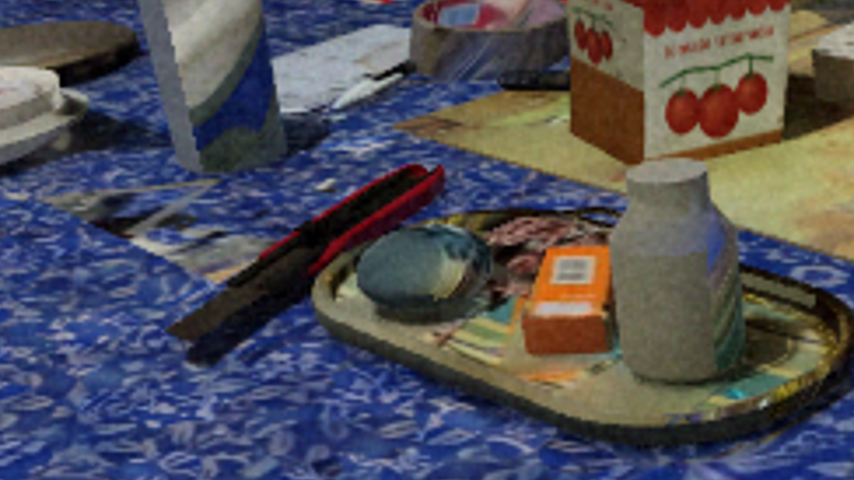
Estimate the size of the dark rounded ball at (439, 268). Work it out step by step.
True size ≈ 5.2 cm
Endpoints: (357, 268), (492, 268)
Size in the image = 492 − 357 = 135 px
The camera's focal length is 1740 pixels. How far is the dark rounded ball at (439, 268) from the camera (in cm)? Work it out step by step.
Depth = focal length × true size ÷ size in the image = 1740 × 5.2 ÷ 135 = 67.0 cm
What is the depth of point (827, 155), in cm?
82.4
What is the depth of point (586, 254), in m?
0.681
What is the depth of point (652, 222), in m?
0.591
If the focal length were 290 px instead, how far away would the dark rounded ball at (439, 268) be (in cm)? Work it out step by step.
Depth = focal length × true size ÷ size in the image = 290 × 5.2 ÷ 135 = 11.2 cm
